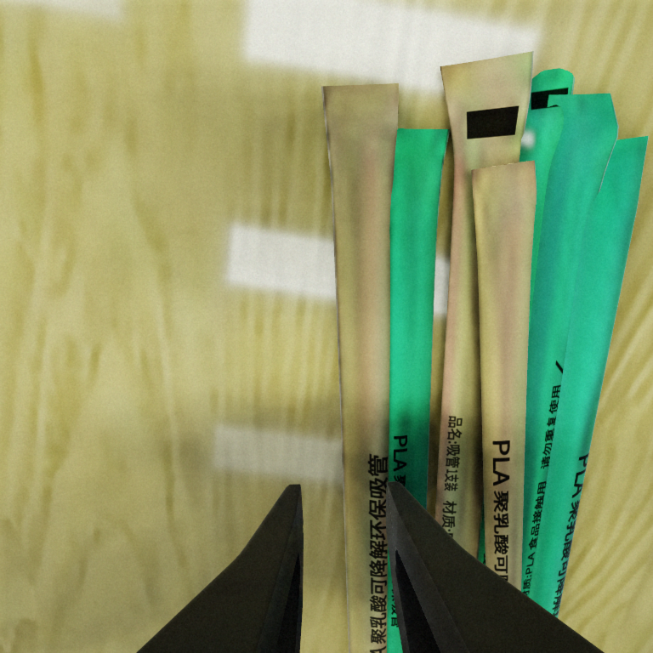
Lateral offset, tool tip to the green straw seen at x=580, y=371?
(A) right by 5.7 cm
(B) left by 5.7 cm
Answer:
(A)
Which one are the fingertips closer to: the tan straw seen at x=366, y=332 or the point at x=15, y=347?
(A) the point at x=15, y=347
(B) the tan straw seen at x=366, y=332
Answer:
(B)
How far is the green straw seen at x=580, y=371 displaced vertically from the end effector's aim, in the end effector frame?
(A) down by 2.9 cm
(B) up by 2.9 cm
Answer:
(B)
Could you say whether the point at x=145, y=173 or the point at x=464, y=502 is closer to the end effector tips?
(A) the point at x=145, y=173
(B) the point at x=464, y=502
Answer:
(B)
Depth reading at the green straw seen at x=580, y=371?
(A) 11.3 cm
(B) 5.9 cm
(C) 1.6 cm
(D) 3.1 cm
Answer:
(A)
